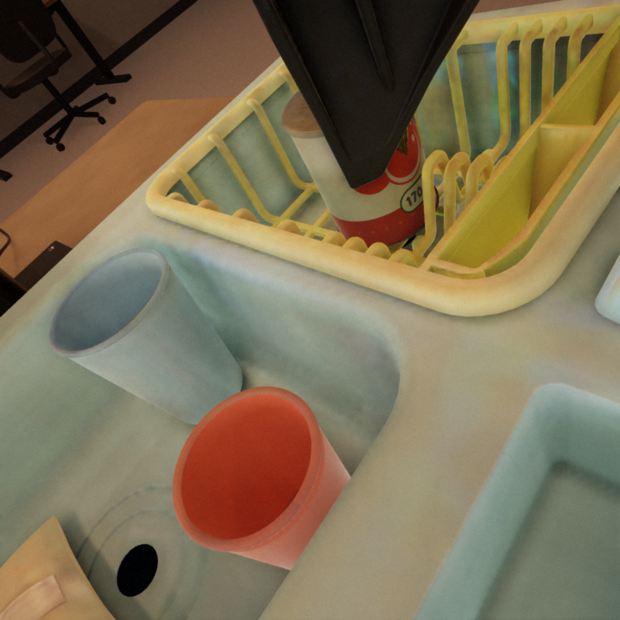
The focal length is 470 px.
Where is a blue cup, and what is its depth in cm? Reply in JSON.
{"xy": [129, 315], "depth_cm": 19.8}
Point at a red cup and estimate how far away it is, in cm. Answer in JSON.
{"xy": [234, 479], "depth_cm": 14.2}
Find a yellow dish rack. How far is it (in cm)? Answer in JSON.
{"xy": [488, 269], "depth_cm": 11.1}
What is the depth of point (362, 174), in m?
0.17
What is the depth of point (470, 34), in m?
0.19
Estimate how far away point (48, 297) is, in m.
0.21
